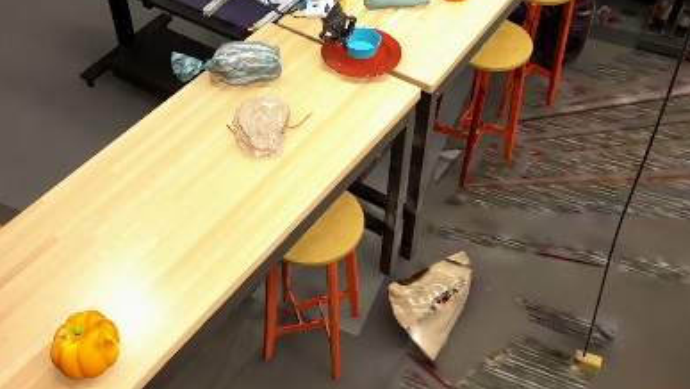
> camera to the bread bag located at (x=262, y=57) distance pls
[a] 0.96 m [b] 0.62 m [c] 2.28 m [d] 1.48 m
c
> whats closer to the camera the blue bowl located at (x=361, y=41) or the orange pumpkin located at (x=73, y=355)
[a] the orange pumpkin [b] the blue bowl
a
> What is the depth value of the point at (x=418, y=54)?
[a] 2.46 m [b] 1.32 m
a
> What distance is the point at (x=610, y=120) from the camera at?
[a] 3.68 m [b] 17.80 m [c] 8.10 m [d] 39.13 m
a
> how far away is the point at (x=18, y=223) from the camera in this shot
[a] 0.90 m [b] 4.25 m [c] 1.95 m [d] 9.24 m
c
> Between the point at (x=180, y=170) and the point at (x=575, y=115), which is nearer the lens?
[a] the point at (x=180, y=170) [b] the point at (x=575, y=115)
a
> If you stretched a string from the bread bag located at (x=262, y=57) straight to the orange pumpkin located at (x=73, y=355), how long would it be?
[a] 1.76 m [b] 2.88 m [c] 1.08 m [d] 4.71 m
c
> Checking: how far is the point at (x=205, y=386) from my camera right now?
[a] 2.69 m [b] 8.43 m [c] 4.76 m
a
